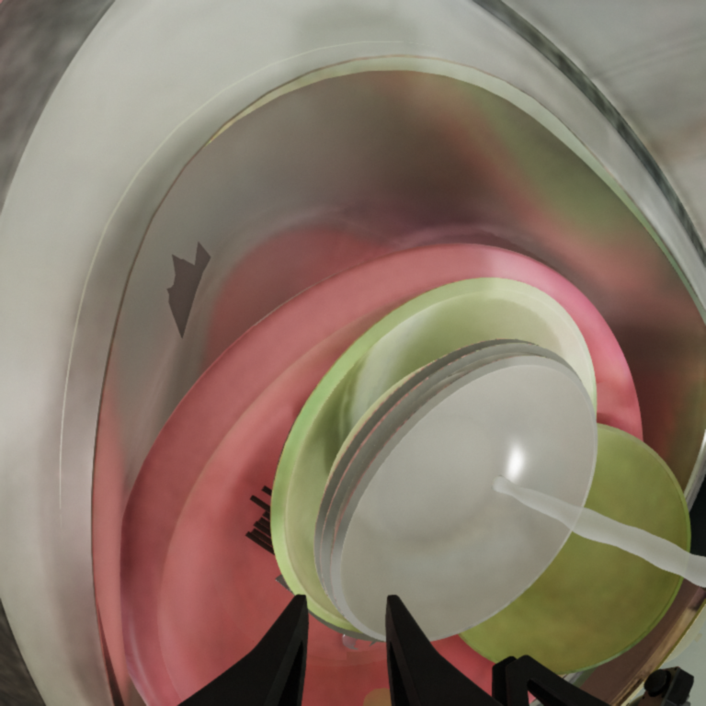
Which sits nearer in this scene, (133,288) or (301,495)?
(133,288)

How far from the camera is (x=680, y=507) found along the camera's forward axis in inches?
6.50

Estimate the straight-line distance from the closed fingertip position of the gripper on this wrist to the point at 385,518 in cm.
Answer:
8.5

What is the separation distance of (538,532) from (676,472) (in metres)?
0.16

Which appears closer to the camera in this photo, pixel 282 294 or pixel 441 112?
pixel 441 112

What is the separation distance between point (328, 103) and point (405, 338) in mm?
111

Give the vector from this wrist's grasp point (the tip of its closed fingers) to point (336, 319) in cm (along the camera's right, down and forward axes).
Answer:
(-0.3, -9.1, 2.5)

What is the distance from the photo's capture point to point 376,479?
17.1 centimetres

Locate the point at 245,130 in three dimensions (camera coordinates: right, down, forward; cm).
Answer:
(-2.6, -5.3, 7.3)

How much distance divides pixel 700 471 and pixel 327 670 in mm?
342

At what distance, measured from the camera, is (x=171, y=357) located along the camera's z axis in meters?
0.15

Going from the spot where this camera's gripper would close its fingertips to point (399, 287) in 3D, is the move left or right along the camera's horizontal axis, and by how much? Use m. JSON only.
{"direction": "right", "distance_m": 0.019}

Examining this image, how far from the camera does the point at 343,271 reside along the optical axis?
12.3cm

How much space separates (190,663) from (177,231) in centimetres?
17.5

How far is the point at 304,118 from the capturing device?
85 millimetres

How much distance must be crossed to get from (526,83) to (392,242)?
155mm

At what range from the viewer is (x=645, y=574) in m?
0.18

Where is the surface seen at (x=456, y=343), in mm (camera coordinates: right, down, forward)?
(56, -5, 191)

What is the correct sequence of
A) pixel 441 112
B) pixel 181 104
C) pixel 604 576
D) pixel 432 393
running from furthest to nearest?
1. pixel 604 576
2. pixel 432 393
3. pixel 441 112
4. pixel 181 104

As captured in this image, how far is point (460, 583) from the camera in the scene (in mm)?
179

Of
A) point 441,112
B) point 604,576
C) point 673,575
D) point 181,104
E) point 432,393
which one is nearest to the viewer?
point 181,104

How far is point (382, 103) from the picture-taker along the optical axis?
0.287 ft

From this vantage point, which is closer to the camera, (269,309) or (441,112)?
(441,112)

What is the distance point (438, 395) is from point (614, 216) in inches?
3.95

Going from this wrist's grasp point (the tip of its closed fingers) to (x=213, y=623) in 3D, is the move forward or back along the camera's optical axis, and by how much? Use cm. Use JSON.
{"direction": "forward", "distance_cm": 5.3}

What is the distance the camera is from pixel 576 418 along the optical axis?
0.16 meters

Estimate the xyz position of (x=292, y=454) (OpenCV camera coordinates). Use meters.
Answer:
(-0.022, 0.037, 0.128)
